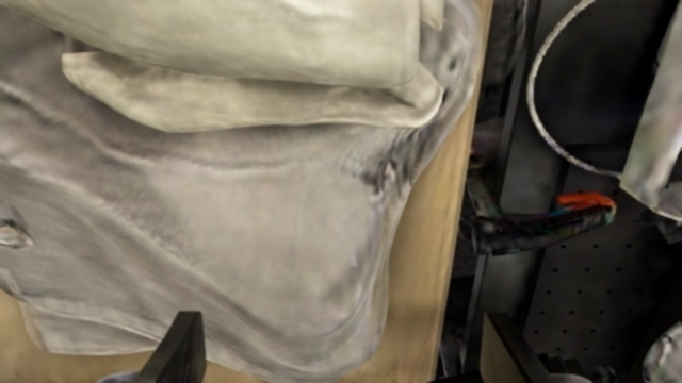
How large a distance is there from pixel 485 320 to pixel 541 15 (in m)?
0.211

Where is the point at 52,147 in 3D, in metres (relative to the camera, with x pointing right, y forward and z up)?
(-0.096, 0.163, 0.015)

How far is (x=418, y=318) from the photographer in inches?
10.61

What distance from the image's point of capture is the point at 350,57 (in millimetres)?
122

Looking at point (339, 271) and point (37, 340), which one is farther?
point (37, 340)

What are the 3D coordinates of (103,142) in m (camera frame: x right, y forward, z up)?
(-0.080, 0.166, 0.017)

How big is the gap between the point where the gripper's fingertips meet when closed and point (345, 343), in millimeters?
45

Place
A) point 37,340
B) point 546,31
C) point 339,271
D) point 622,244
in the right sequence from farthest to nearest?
point 622,244
point 546,31
point 37,340
point 339,271

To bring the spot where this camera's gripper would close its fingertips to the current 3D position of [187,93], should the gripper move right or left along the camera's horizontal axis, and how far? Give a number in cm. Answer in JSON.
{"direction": "left", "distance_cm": 4.6}

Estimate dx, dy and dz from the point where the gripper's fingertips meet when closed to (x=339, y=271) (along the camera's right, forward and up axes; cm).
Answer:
(-0.2, 0.6, 1.5)

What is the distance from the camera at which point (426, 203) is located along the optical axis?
0.224m

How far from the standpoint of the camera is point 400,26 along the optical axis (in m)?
0.120

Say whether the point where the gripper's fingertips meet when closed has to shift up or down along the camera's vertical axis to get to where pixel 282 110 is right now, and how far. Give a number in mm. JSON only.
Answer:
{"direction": "up", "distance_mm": 67}

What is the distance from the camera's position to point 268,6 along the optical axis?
11.1cm

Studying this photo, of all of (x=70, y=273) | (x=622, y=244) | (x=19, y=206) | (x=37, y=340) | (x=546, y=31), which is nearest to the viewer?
(x=19, y=206)

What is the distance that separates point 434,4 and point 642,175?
0.207 meters

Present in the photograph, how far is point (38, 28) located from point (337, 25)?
0.109 meters

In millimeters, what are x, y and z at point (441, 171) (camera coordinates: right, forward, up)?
(44, 215, 9)

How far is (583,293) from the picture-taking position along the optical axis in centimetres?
40.5

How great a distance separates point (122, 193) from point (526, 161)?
27.2cm

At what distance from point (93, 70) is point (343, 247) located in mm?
97

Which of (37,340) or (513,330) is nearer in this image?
(513,330)

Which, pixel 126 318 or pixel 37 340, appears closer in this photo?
pixel 126 318

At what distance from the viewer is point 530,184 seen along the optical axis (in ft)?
1.166

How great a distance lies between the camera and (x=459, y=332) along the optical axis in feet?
1.678

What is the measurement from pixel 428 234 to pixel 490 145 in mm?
212

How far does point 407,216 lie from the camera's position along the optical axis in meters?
0.229
